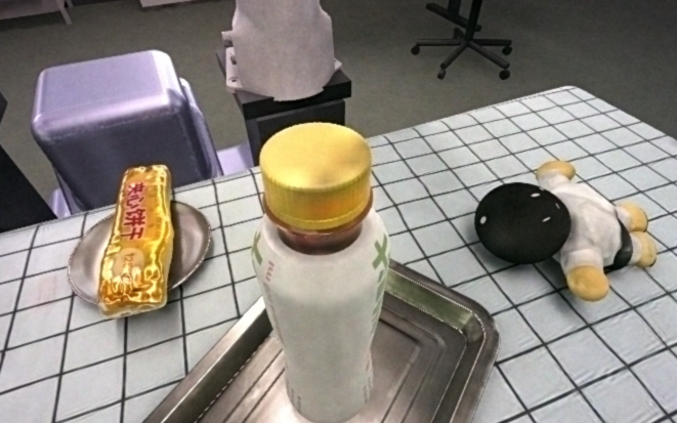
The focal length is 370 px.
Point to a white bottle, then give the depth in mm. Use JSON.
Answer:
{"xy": [321, 300], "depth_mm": 140}

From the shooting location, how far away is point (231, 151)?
42.82 inches

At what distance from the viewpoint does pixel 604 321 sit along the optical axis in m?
0.312

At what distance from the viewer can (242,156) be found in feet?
3.502

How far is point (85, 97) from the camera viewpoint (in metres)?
0.529

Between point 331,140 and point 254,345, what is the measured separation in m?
0.219

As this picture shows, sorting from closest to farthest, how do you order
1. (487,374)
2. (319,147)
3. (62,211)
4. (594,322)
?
(319,147) → (487,374) → (594,322) → (62,211)

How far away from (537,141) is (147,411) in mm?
522

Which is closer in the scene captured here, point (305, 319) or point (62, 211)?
point (305, 319)

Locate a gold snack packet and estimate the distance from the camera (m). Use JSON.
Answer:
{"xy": [134, 223], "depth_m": 0.316}

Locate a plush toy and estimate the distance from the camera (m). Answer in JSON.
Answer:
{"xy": [553, 223], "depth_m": 0.311}

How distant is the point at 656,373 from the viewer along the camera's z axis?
0.919ft

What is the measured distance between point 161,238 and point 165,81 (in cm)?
36.0

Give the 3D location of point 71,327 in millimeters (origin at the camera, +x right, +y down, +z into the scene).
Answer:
(-226, 98, 310)

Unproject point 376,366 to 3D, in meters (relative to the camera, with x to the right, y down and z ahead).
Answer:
(0.029, 0.120, 0.285)

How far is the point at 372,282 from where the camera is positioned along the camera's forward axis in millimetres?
146

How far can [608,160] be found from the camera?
470mm

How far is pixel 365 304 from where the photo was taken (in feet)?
0.502

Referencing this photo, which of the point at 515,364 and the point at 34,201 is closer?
the point at 515,364

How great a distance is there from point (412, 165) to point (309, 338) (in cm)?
33.7
